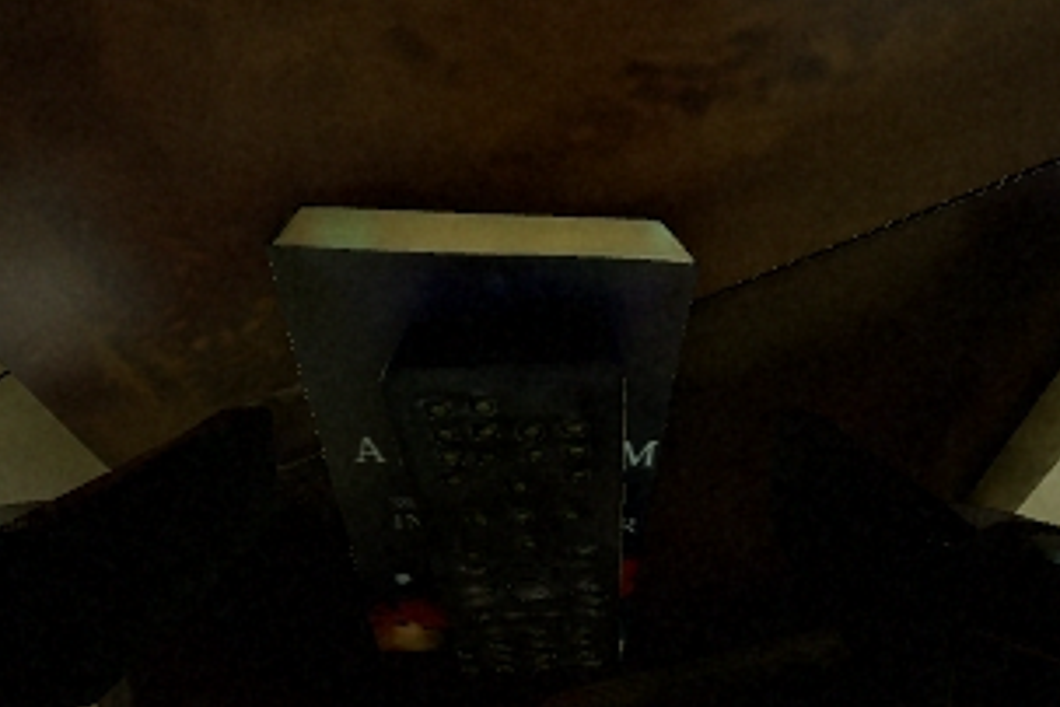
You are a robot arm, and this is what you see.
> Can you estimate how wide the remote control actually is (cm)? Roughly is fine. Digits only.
6
